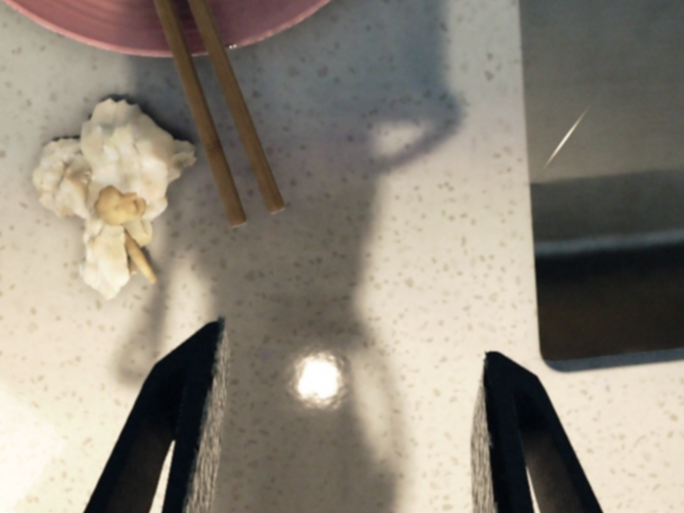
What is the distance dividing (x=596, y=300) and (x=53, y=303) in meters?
0.290

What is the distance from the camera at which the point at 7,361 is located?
1.109ft

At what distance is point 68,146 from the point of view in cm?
31.9

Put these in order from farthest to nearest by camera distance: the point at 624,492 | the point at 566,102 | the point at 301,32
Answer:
the point at 566,102, the point at 624,492, the point at 301,32

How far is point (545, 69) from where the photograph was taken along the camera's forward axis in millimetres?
542

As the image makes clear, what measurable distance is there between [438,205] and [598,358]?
0.107 metres

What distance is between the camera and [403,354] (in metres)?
0.346

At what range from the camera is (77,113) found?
323 mm

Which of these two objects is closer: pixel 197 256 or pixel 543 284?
pixel 197 256

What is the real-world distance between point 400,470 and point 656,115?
1.109 feet

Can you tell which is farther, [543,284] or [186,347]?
[543,284]

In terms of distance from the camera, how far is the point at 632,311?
1.397 ft

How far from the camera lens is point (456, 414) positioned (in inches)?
13.84

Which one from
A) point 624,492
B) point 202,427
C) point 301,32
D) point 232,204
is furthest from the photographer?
point 624,492

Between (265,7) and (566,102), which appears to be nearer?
(265,7)

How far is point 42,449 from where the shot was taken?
345mm

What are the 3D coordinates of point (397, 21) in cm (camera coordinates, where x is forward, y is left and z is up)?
(32.4, -2.3, 9.7)

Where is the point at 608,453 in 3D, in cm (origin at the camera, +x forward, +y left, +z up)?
(35.8, -12.0, -8.9)

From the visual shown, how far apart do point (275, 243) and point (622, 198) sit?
320 millimetres

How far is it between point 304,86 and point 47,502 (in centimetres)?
21.3

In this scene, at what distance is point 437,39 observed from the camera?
0.326 m

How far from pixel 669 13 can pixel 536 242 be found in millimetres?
181

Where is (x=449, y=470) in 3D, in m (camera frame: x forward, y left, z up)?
(0.356, -0.048, -0.096)
